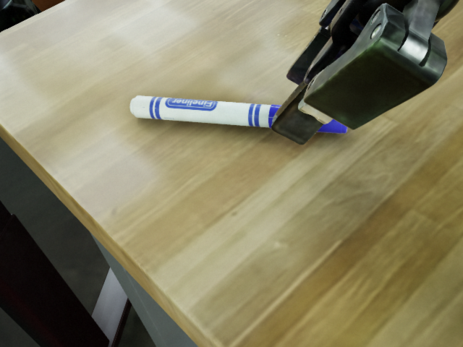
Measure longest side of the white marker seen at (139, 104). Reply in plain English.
90 millimeters, roughly.
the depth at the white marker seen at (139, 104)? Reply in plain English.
Looks like 307 millimeters.
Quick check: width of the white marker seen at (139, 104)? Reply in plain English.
The white marker seen at (139, 104): about 14 millimeters.
